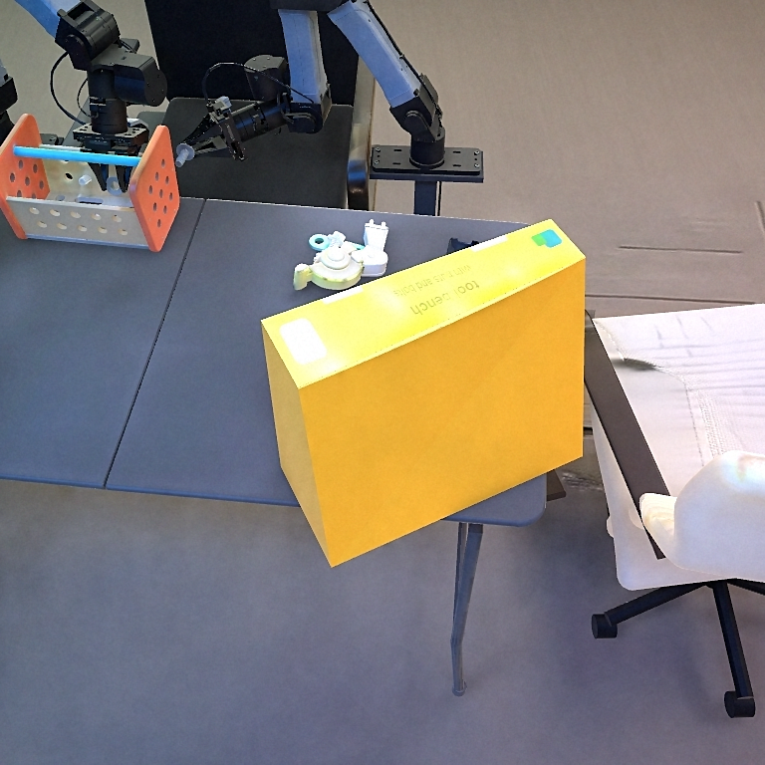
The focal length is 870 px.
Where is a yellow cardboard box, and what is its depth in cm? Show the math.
Location: (386, 409)
Edge pixels: (279, 449), (583, 343)
Apparent span = sqrt((583 - 279)^2 + (449 - 343)^2) = 322 px
Physical span: about 40.8 cm
Distance = focal length * physical span / apparent span = 870 * 40.8 / 322 = 110.2 cm
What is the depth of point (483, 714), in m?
1.69
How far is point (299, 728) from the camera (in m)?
1.67
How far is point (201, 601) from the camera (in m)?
1.83
